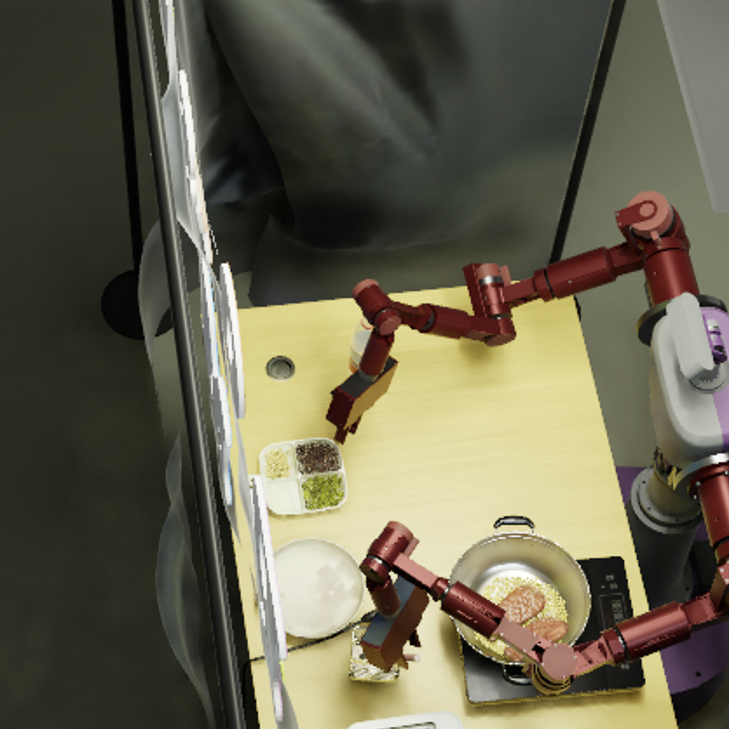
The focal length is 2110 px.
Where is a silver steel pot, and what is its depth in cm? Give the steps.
Position in the image: (510, 555)
Edge pixels: (474, 543), (591, 604)
Apparent size = sqrt((591 - 474)^2 + (604 - 543)^2) = 132 px
Physical size: about 25.4 cm
Depth = focal length * physical size / apparent size = 2110 * 25.4 / 132 = 406.0 cm
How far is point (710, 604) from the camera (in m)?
3.793
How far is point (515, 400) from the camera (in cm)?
437.9
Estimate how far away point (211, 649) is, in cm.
481.9
